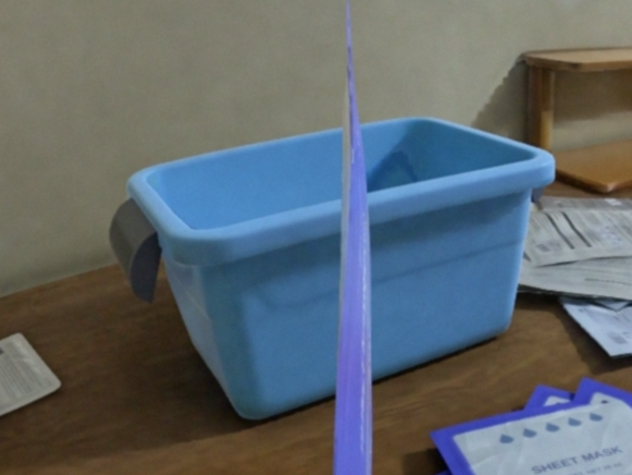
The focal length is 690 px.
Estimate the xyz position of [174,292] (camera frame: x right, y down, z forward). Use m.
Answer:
(-0.093, 0.035, 0.450)

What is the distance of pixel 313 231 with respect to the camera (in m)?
0.341

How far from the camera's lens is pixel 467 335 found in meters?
0.439

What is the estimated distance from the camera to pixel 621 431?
32.5 centimetres

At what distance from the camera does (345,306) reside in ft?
0.267

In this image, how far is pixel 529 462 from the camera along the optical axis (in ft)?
1.029

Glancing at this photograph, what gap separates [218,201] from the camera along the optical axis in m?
0.478

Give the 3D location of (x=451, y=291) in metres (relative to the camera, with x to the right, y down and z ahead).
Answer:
(0.083, 0.033, 0.417)

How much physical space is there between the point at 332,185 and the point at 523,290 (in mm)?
163

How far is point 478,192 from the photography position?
0.378 meters

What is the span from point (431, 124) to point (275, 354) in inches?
9.24

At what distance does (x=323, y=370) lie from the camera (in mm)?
396

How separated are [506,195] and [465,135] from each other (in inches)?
3.58

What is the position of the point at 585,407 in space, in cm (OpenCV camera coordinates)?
(14.9, 9.3, 35.5)

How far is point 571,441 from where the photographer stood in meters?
0.324

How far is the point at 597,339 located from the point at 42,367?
0.393m
